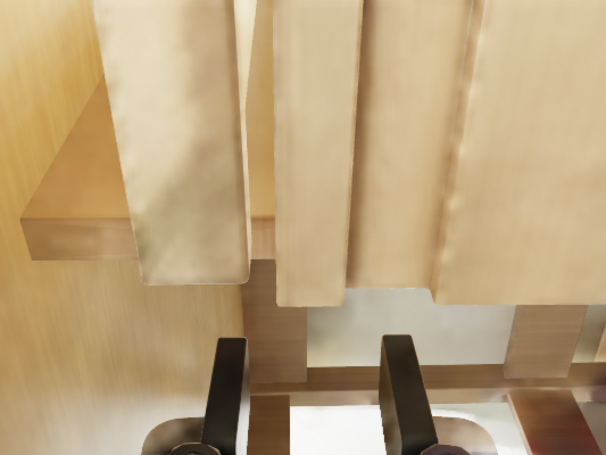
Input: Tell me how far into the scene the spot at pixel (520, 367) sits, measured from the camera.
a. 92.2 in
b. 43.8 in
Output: b.
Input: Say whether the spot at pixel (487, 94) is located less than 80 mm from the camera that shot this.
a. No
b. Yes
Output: a.
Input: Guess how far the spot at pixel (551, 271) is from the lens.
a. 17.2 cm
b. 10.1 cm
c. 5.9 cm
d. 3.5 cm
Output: a.
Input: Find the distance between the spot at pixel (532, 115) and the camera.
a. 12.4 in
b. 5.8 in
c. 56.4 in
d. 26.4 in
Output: b.
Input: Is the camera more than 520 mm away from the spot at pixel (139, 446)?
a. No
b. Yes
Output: a.
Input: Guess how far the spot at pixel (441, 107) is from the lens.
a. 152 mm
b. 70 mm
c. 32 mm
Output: a.
